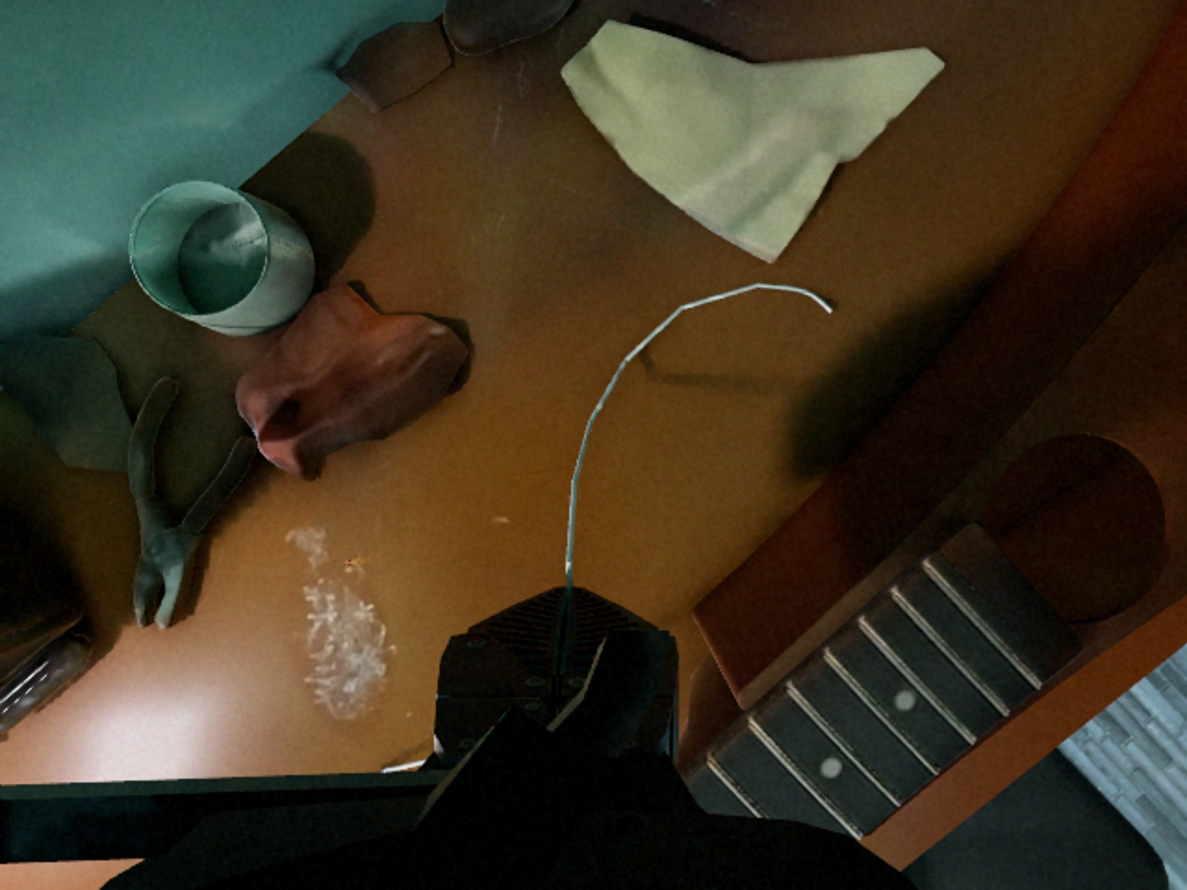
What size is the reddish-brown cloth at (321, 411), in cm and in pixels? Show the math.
Physical size ≈ 8.8 cm
Opposite edges: (275, 465), (405, 315)
Size in the image = √((405 − 275)² + (465 − 315)²) = 198 px
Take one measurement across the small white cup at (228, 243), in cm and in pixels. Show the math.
Physical size ≈ 5.5 cm
Opposite edges: (194, 320), (250, 194)
Size in the image = √((250 − 194)² + (320 − 194)²) = 138 px
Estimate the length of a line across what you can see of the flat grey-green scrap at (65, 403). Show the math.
Physical size ≈ 5.6 cm
Opposite edges: (62, 459), (69, 337)
Size in the image = √((69 − 62)² + (459 − 337)²) = 122 px
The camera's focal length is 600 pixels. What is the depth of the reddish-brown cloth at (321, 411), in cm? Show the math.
Depth = focal length × physical size / size in the image = 600 × 8.8 / 198 = 26.7 cm
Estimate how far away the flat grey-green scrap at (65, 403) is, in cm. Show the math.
Depth = focal length × physical size / size in the image = 600 × 5.6 / 122 = 27.5 cm
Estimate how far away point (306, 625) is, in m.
0.28
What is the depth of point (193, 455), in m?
0.28
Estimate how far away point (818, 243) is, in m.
0.27
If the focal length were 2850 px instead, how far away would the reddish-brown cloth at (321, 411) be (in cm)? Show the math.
Depth = focal length × physical size / size in the image = 2850 × 8.8 / 198 = 126.7 cm
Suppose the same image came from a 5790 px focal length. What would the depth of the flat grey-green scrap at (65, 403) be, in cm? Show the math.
Depth = focal length × physical size / size in the image = 5790 × 5.6 / 122 = 265.8 cm
